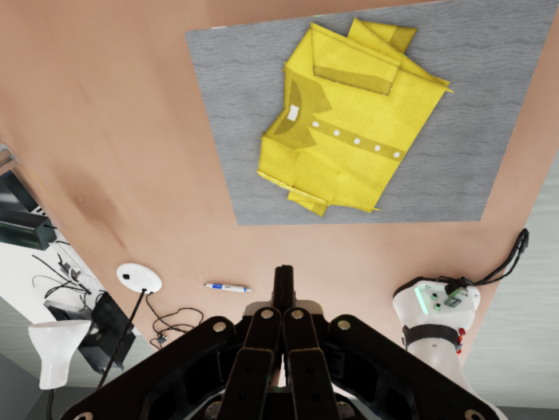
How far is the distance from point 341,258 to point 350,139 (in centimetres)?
40.3

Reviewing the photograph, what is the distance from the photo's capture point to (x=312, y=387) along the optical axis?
8.7cm

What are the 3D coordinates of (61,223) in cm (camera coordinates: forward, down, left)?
(85.4, 3.8, 60.2)

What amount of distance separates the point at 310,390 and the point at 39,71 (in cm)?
76.1

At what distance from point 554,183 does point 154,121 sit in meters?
1.711

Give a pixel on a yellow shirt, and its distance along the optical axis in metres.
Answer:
(313,144), 0.502 metres

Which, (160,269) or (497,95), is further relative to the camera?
(160,269)

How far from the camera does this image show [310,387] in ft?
0.286

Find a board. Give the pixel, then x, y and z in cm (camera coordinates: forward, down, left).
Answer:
(510, 28), at (38.3, -23.3, -29.8)

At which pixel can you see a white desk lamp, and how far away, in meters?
(49, 340), 0.629 meters

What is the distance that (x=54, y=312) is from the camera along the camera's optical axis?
1100 millimetres

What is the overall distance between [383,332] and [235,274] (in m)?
0.535

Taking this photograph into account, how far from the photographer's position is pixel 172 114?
2.018 feet

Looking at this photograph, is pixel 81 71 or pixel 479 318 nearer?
pixel 81 71

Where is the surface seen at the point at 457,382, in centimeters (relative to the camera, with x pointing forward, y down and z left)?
(60.9, 36.0, -37.3)

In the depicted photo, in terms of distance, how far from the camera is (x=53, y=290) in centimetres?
120.5

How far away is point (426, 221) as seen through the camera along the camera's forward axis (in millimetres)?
582

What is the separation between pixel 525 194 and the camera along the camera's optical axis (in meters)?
0.618

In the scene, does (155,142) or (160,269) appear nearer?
(155,142)

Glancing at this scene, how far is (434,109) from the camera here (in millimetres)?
454
